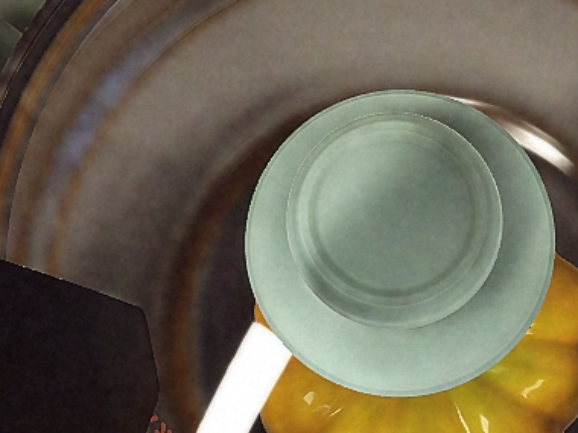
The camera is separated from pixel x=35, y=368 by 8.3 cm.
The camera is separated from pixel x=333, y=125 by 16.4 cm.
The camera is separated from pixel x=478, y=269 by 13.4 cm.
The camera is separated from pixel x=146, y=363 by 11.0 cm.
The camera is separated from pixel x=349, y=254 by 13.6 cm.
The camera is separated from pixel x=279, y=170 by 16.5 cm.
